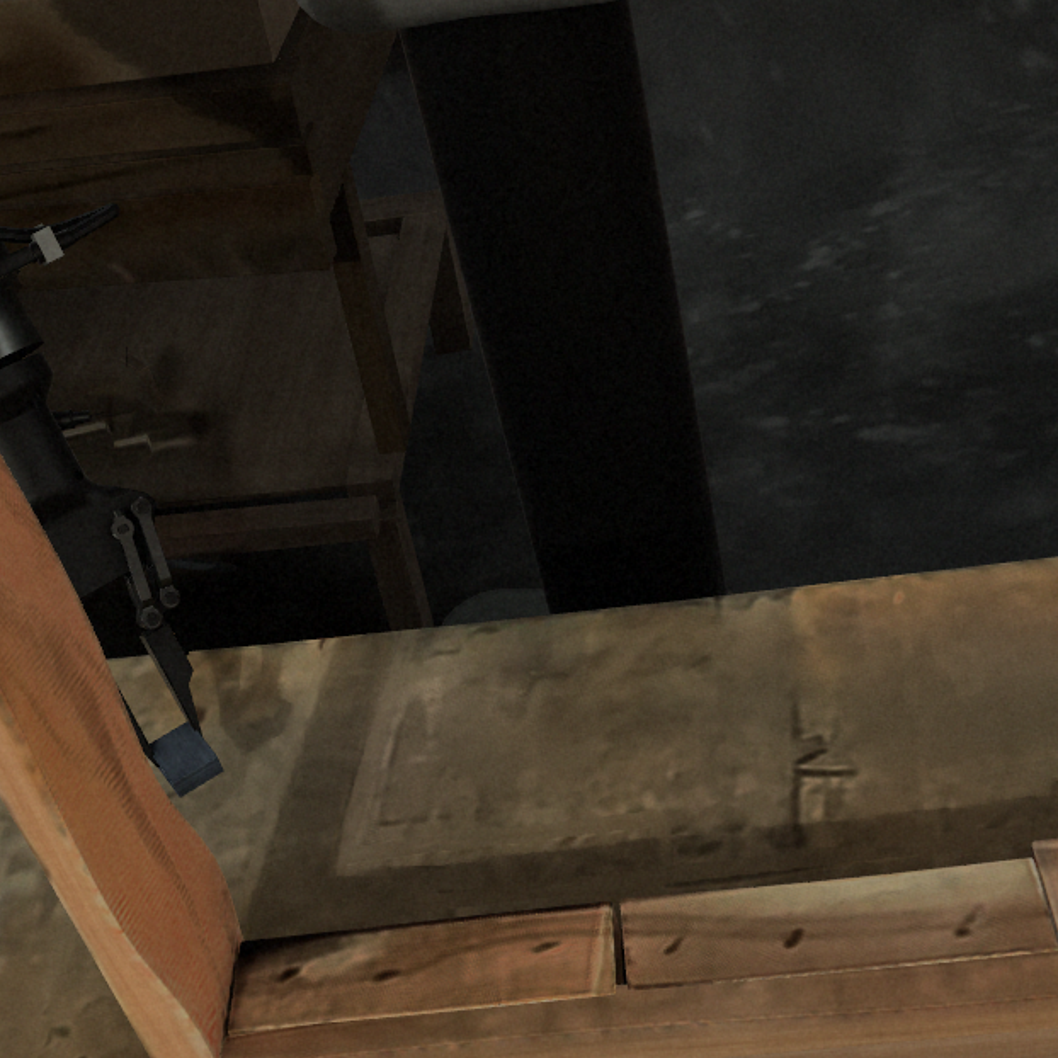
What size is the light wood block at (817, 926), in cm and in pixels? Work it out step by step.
Actual size: about 15.8 cm
Edge pixels: (624, 946), (1046, 904)
Apparent size = sqrt((1046 - 624)^2 + (946 - 904)^2) = 424 px
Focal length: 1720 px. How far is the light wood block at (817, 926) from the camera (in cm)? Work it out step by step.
Distance from the camera = focal length * actual size / apparent size = 1720 * 15.8 / 424 = 64.1 cm
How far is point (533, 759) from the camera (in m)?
0.834
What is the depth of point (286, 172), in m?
1.570
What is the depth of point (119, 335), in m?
2.316
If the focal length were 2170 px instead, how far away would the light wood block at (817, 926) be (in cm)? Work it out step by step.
Distance from the camera = focal length * actual size / apparent size = 2170 * 15.8 / 424 = 80.9 cm
